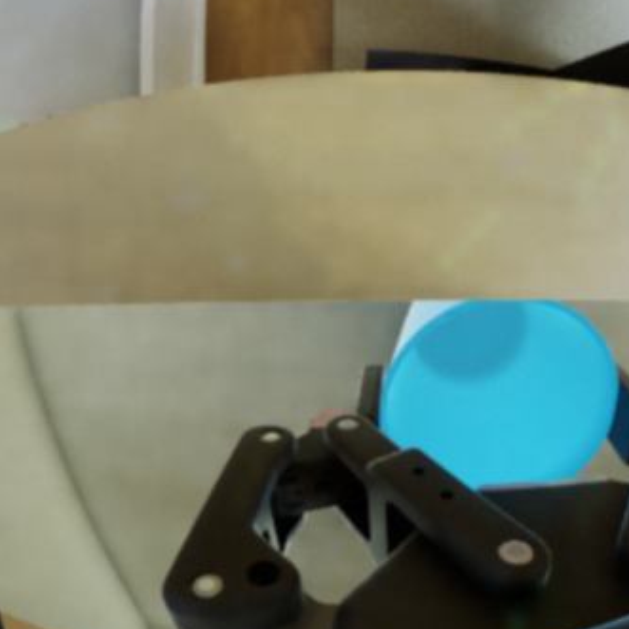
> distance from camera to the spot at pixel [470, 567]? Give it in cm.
6.4cm.
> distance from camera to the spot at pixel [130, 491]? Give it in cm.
31.0cm.
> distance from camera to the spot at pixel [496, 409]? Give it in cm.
18.7cm.
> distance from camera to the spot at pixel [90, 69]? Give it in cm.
46.2cm.
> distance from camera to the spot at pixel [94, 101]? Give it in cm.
48.2cm.
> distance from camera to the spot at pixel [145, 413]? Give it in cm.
28.2cm.
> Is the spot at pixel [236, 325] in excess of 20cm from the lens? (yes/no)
Yes.
